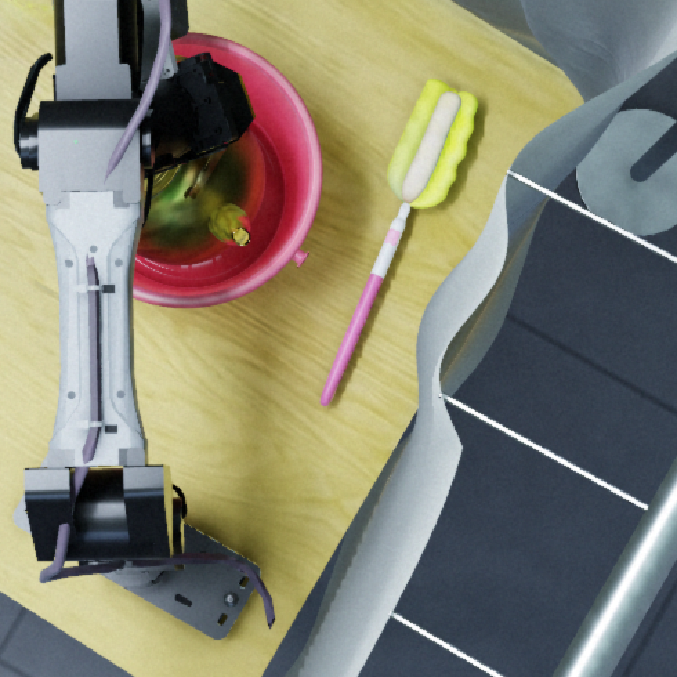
Q: How much distance separates the camera from the spot at (290, 201), in meters? Roughly is fine.
A: 2.2
Q: What's farther from the viewpoint: the yellow sponge brush seen at (445, 148) or the spot at (640, 593)?
A: yellow sponge brush seen at (445, 148)
Q: Depth difference? the spot at (659, 270) vs. the spot at (158, 265). Measure in meters. Roughly is fine.
A: 0.8
